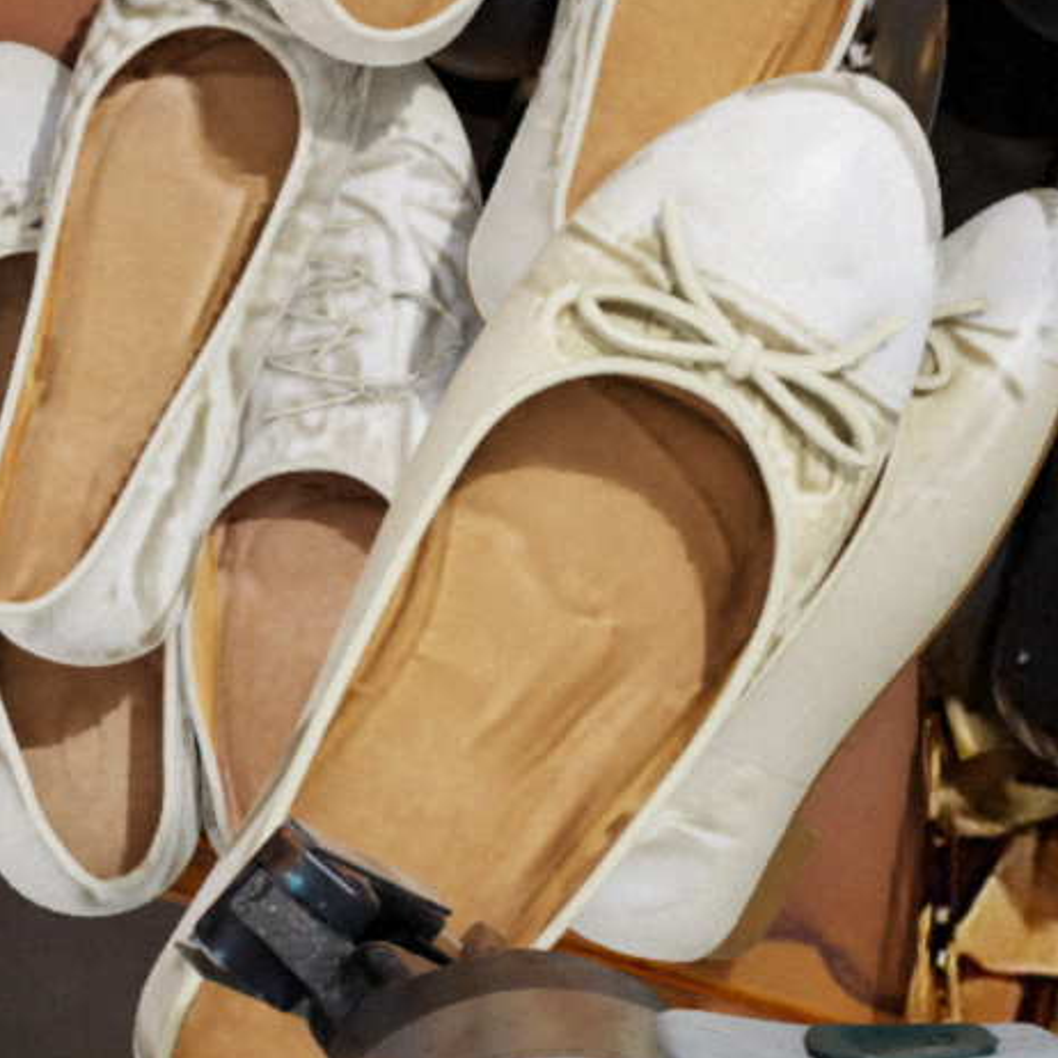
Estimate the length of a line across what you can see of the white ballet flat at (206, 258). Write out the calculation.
Actual span ≈ 7.2 cm
Opposite edges: (46, 205), (295, 288)
Span in pixels = sqrt((295 - 46)^2 + (288 - 205)^2) = 262 px
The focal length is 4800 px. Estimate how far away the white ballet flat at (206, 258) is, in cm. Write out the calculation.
Distance = focal length * actual span / span in pixels = 4800 * 7.2 / 262 = 131.9 cm
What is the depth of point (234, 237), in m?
1.34
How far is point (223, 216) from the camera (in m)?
1.34
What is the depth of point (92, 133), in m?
1.35
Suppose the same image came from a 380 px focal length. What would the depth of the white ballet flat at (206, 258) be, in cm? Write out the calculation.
Distance = focal length * actual span / span in pixels = 380 * 7.2 / 262 = 10.4 cm
